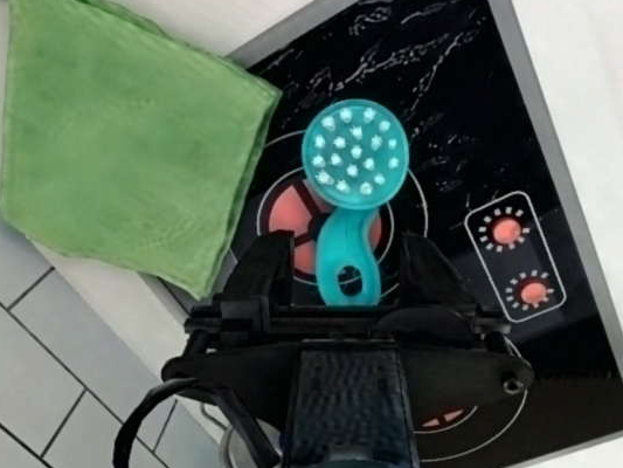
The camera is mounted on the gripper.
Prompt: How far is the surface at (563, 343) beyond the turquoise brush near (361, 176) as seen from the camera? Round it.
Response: Roughly 5 cm farther from the camera.

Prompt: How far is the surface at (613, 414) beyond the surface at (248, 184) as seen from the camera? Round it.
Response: Roughly 5 cm farther from the camera.

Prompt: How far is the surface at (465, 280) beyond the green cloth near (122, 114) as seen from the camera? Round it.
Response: Roughly 3 cm farther from the camera.

